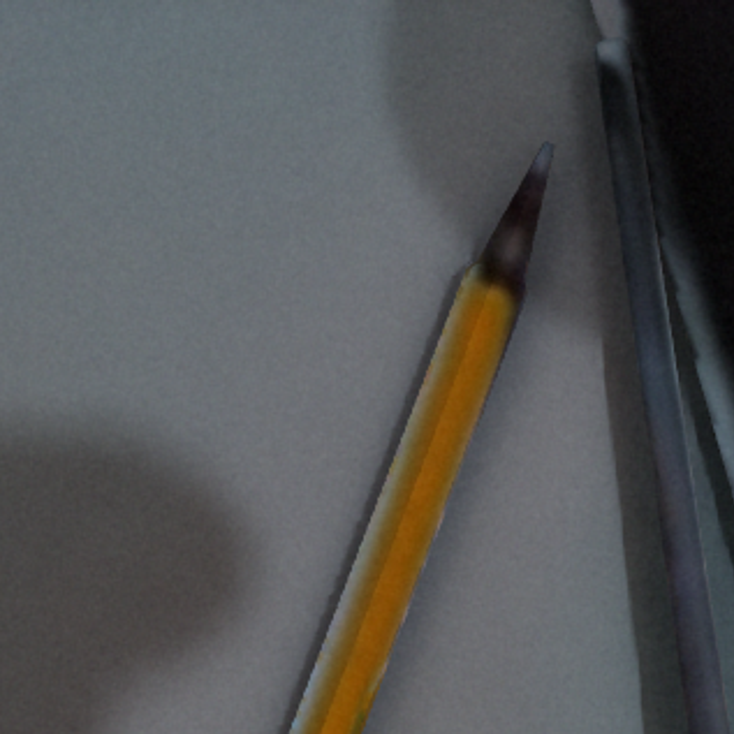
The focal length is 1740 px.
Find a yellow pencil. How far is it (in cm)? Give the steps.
Pixel: (475, 329)
Opposite edges: (384, 481), (446, 505)
Span in the image = √((446 - 384)² + (505 - 481)²) = 66 px
Actual span ≈ 1.0 cm
Depth = focal length × actual span / span in the image = 1740 × 1.0 / 66 = 26.4 cm
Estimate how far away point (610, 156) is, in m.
0.272
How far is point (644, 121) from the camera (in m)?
0.278
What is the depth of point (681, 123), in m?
0.276
